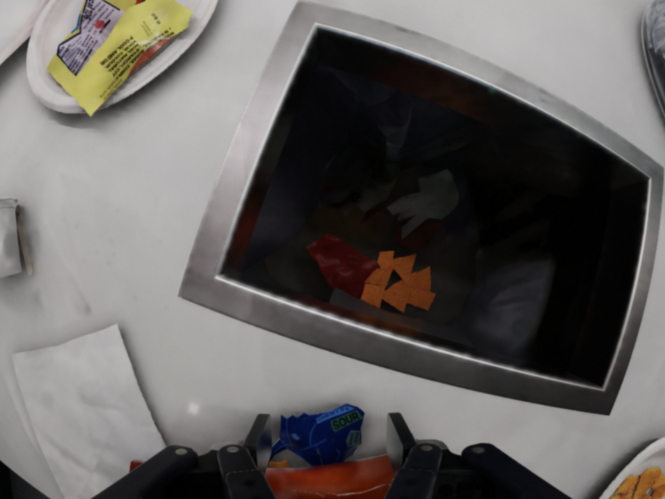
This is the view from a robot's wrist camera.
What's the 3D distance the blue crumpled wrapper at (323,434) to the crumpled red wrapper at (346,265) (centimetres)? Straight line: 35.9 centimeters.
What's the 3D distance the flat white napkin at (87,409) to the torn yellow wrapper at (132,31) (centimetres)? Straight line: 22.4 centimeters.
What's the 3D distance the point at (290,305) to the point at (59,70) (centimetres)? Straight line: 20.9 centimeters.
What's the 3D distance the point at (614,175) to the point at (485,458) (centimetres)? Straight line: 23.1 centimeters.
